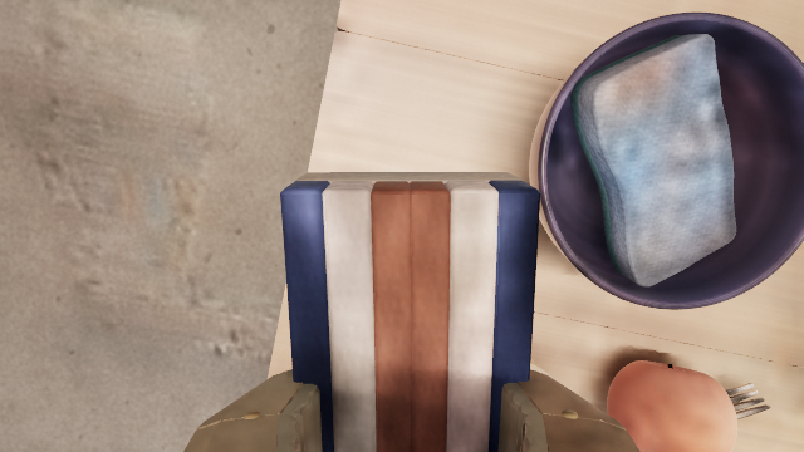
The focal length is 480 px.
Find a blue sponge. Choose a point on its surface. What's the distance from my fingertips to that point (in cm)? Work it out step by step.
Where the fingertips would meet: at (408, 392), depth ≈ 13.7 cm
Blue sponge: at (624, 107), depth ≈ 21.7 cm
Ahead = object depth - fingertip depth = 21.7 - 13.7 = 8.0 cm
Right of the fingertips ≈ 9.9 cm
Down from the fingertips ≈ -10.2 cm
Straight-line distance = √(ahead² + right² + down²) = √(8.0² + 9.9² + (-10.2)²) = 16.3 cm
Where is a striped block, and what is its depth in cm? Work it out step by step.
Location: (390, 275)
Opposite edges: (288, 312), (533, 312)
Size in pixels = 533 - 288 = 245 px
Physical size ≈ 5.6 cm
Distance from the camera = focal length × physical size / size in pixels = 480 × 5.6 / 245 = 11.0 cm
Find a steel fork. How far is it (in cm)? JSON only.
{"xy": [740, 416], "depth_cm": 31.7}
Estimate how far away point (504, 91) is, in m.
0.303
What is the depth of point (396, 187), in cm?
10.7
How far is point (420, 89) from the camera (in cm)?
30.2
